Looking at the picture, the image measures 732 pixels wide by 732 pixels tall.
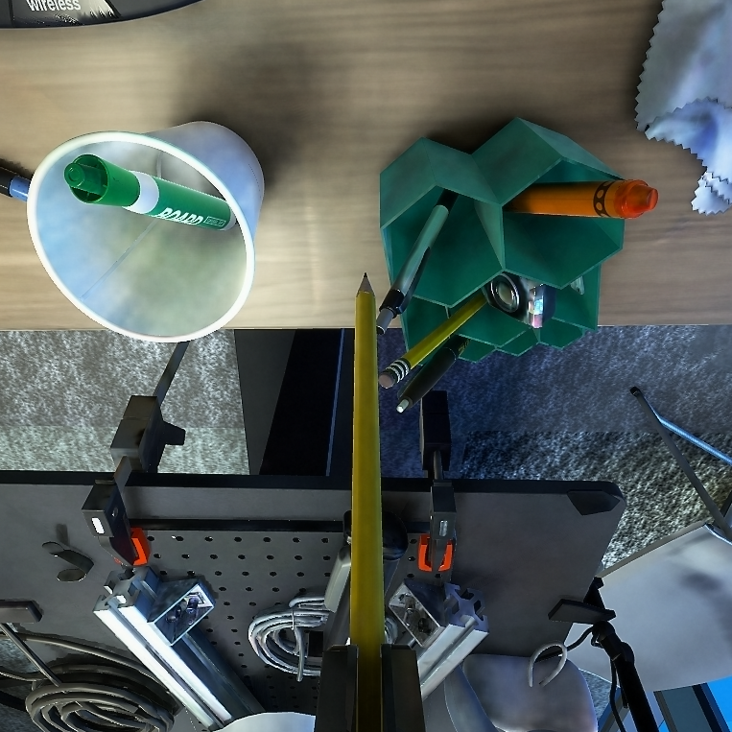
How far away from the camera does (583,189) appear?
221 millimetres

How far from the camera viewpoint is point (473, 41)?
10.31 inches

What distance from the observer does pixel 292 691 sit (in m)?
0.624

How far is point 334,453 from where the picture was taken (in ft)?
4.567

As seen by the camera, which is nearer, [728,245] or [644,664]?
[728,245]

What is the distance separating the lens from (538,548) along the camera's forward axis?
0.479 meters

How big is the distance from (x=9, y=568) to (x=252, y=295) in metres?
0.397

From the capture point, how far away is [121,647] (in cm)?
59.3

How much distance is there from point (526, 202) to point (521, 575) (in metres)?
0.379

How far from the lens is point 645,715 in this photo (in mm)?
452

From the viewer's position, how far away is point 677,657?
47.74 inches

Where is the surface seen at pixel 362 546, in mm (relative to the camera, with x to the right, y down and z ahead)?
(-1, 42, 122)

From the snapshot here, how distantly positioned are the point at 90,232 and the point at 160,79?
0.096m

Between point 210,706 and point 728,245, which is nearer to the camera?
point 728,245

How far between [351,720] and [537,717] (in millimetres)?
574

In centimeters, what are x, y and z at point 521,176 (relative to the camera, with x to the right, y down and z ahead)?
(6.7, -8.1, 22.6)

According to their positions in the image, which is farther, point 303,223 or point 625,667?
point 625,667
